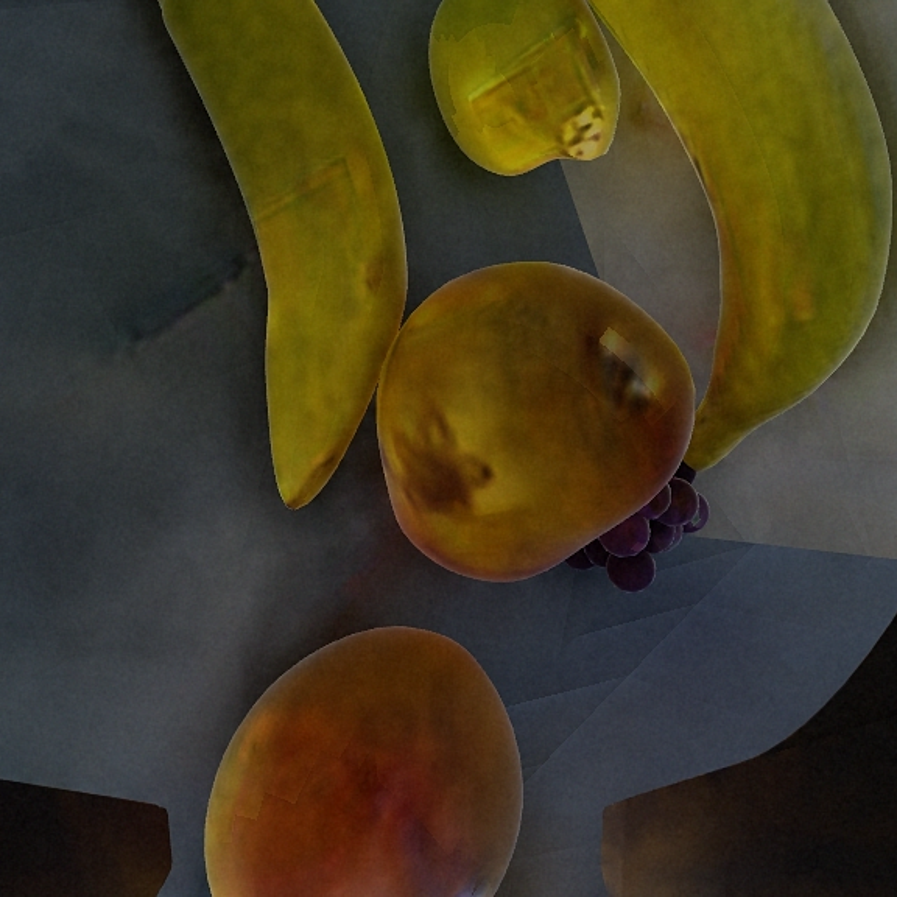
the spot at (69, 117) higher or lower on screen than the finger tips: Higher
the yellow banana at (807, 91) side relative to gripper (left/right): Right
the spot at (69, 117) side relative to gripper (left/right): Left
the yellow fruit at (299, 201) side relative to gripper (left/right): Left
